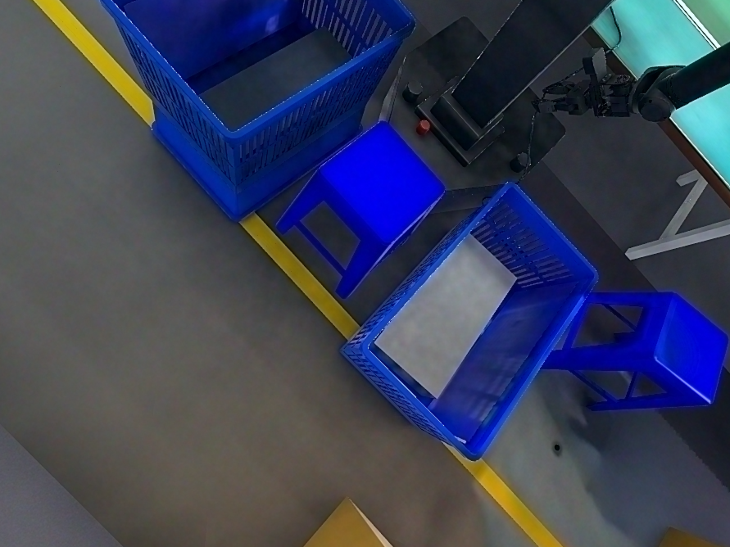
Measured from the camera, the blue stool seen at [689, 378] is 1162 millimeters away.
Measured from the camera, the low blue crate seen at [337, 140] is 1457 millimeters away.
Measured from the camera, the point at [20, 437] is 1104 millimeters away.
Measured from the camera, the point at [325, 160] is 1486 millimeters away.
